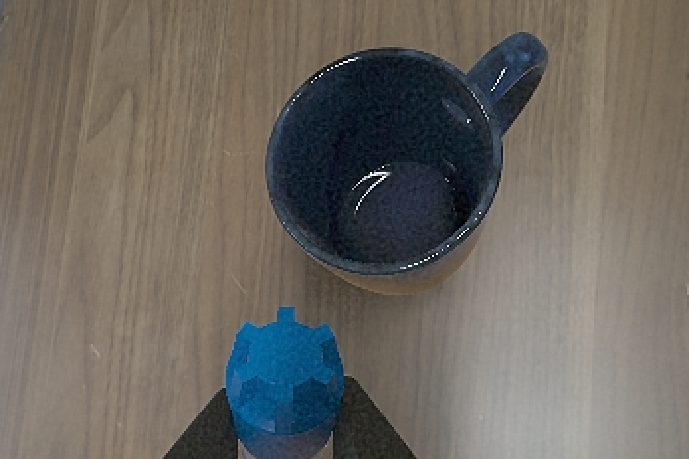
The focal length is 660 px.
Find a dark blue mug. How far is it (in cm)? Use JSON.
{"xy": [375, 157], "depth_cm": 32.3}
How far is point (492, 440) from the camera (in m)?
0.31
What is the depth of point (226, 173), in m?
0.36
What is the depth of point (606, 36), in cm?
32.8
